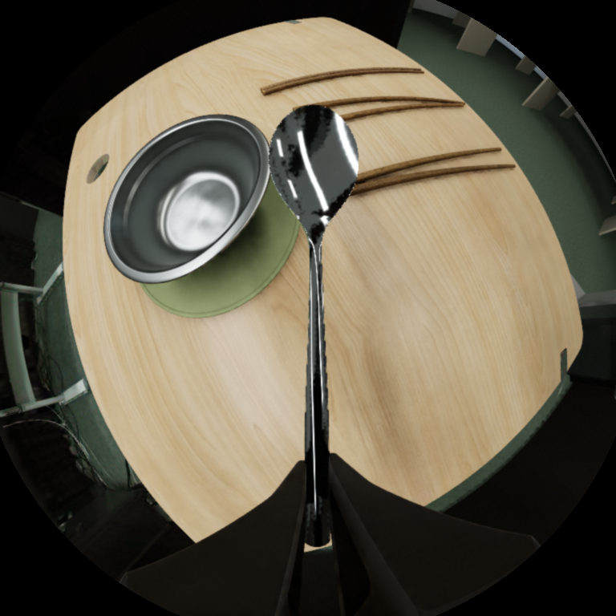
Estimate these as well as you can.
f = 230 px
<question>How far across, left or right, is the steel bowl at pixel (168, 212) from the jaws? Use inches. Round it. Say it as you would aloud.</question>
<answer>Five inches to the left.</answer>
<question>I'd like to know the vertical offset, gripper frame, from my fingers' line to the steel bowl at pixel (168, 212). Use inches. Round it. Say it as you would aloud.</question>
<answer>Six inches up.</answer>
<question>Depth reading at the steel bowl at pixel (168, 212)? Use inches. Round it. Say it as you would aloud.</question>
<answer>Seven inches.</answer>
